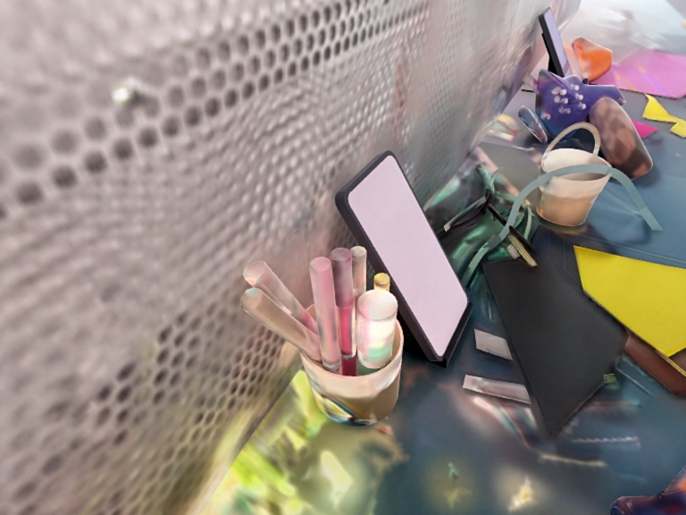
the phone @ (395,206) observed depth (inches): 12.7
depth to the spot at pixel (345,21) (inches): 9.3
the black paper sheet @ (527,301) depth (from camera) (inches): 15.4
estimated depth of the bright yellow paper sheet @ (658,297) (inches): 15.2
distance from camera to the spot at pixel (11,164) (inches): 4.7
